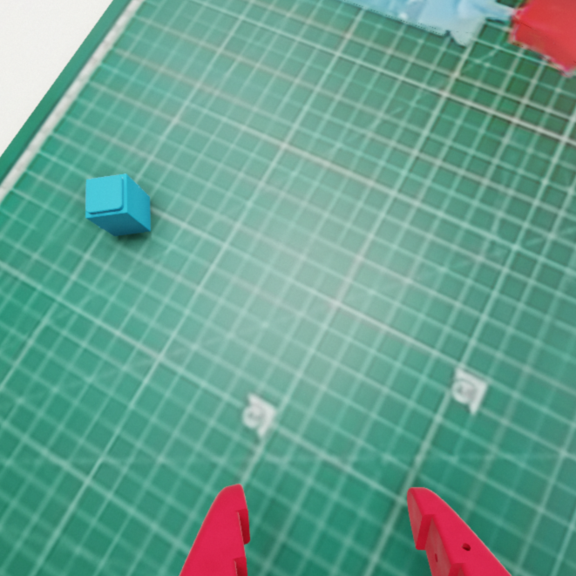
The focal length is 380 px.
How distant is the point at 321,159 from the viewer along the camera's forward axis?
159 mm

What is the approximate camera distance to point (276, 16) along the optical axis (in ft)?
0.577

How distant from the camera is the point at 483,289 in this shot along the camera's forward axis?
0.141 metres

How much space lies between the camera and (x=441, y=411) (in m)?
0.134

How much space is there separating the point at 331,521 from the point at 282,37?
0.198 m

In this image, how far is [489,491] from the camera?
0.127 meters

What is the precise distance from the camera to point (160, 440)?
141 millimetres

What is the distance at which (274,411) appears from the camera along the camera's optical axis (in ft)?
0.457

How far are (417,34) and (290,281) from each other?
0.124 meters

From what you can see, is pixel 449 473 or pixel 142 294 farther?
pixel 142 294

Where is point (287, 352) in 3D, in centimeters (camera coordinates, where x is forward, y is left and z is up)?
(14.3, 0.0, -2.4)

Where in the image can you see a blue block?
[104,199]

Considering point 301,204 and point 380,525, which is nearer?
point 380,525

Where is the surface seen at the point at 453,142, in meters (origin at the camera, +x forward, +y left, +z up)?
(0.154, -0.067, 0.059)

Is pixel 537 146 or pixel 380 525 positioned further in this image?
pixel 537 146

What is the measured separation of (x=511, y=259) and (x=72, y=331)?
172mm

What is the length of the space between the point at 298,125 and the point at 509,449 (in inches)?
5.76

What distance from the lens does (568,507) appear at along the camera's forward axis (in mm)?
124
